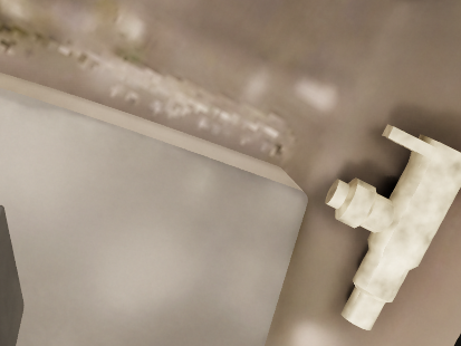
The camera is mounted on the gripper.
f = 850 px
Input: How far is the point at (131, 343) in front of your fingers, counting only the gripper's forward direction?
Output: 1.0in
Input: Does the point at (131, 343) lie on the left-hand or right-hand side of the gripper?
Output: Left
